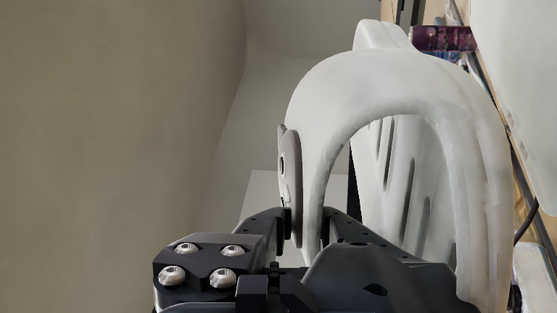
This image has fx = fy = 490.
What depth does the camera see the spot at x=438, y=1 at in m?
Approx. 1.451 m.
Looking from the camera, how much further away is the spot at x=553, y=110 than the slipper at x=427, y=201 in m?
Approx. 0.057 m.
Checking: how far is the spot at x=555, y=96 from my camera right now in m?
Approx. 0.211 m.
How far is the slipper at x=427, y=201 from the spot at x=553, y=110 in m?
Approx. 0.098 m.
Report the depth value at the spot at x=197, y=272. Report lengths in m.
Approx. 0.094 m.
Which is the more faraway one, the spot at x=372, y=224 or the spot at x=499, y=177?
The spot at x=372, y=224.
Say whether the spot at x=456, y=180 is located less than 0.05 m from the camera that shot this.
No.
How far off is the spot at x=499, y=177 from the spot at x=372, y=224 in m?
Approx. 0.138 m.
